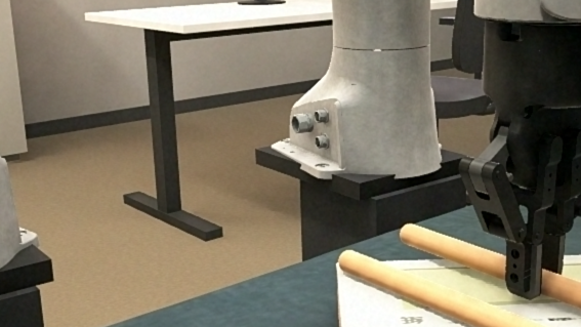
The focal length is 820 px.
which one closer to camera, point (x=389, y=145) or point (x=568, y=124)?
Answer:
Point (x=568, y=124).
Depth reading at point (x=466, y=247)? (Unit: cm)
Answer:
~55.8 cm.
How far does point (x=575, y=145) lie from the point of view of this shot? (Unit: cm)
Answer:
~48.7 cm.
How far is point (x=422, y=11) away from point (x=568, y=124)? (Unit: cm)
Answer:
~41.6 cm.
